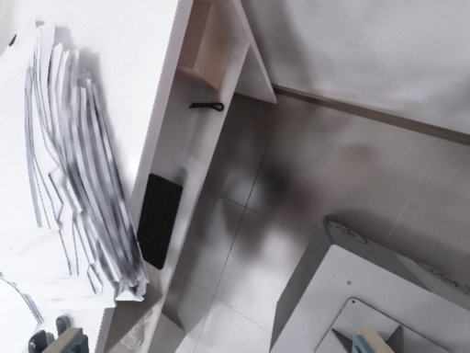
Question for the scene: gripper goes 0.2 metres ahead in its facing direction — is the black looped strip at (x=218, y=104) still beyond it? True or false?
true

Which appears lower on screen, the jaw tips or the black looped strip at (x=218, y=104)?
the jaw tips

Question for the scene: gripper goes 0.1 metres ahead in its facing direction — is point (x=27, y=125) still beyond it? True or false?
true

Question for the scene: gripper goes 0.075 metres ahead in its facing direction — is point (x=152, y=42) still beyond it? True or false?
true

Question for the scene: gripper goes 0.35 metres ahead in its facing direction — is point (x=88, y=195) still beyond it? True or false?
false

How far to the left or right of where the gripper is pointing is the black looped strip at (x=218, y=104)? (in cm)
left: 3.4 centimetres

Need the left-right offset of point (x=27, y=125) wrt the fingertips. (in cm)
left: 25.0 centimetres

